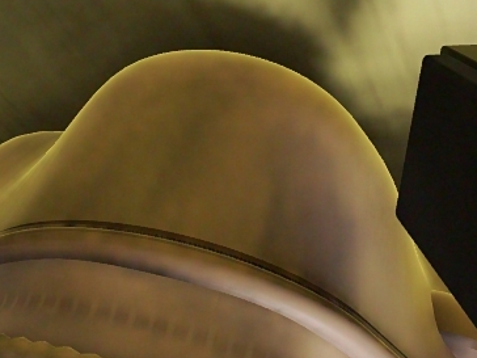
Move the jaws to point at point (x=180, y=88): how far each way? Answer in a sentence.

Aiming the tool tip at point (x=180, y=88) without moving forward requires 1 mm to the right and 6 mm up.

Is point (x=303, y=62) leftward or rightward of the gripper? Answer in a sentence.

With the gripper as reference, point (x=303, y=62) sits to the right.

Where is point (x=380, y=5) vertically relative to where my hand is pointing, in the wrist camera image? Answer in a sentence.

The TCP, moving up or down in the tool frame to center on point (x=380, y=5), needs to go 17 mm up.

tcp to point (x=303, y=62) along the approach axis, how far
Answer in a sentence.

To be level with point (x=303, y=62), the gripper must still advance 35 mm.

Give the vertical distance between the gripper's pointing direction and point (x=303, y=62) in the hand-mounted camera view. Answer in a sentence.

In the gripper's own frame, point (x=303, y=62)'s up/down displacement from the approach line is 4 mm up.

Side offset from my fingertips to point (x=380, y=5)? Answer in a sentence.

To be in line with point (x=380, y=5), the fingertips should slide 38 mm to the right.

